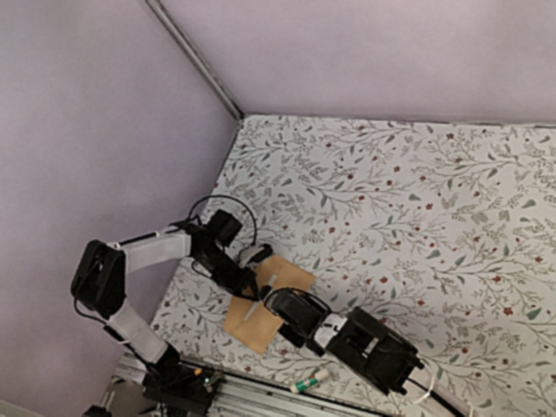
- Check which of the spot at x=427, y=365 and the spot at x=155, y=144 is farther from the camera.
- The more distant is the spot at x=155, y=144.
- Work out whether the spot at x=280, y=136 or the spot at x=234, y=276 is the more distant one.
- The spot at x=280, y=136 is farther.
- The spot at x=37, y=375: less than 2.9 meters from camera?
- yes
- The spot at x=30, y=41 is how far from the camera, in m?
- Approximately 1.56 meters.
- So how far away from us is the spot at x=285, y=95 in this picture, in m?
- I'd estimate 2.01 meters.
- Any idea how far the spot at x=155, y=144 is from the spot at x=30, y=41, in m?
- Roughly 0.44 meters.
